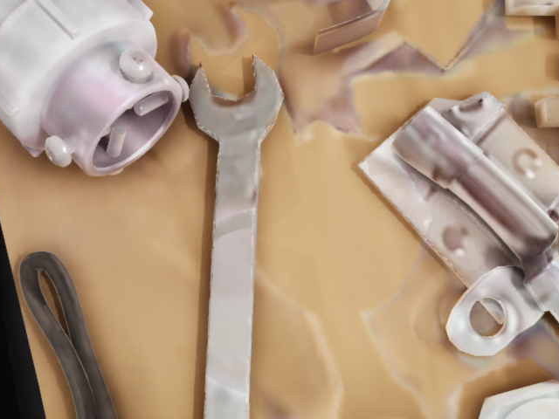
pixel (496, 248) depth estimate - 6.1 inches.
3D dist the curved strip at (369, 22) to the metal bolt latch at (516, 235) - 2.5 inches.
pixel (480, 146) ↔ the dark strap at (86, 375) distance - 4.5 inches.
sensor-to-steel wrench at (231, 386) distance - 5.8 inches.
measured depth of the dark strap at (86, 375) - 5.8 inches.
